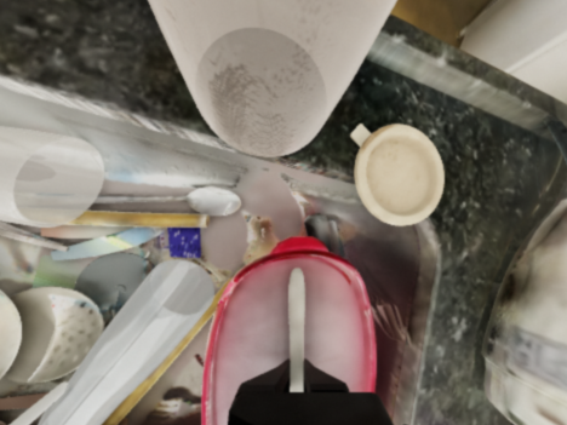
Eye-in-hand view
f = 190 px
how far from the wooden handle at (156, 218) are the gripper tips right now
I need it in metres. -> ~0.205 metres
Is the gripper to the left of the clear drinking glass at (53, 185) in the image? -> no
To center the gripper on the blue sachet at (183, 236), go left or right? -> left
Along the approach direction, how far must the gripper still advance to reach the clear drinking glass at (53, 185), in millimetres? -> ~20 millimetres
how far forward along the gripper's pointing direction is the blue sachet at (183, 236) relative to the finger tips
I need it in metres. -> ~0.052 metres
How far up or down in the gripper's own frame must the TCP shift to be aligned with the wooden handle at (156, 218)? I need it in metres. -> up by 0.130 metres
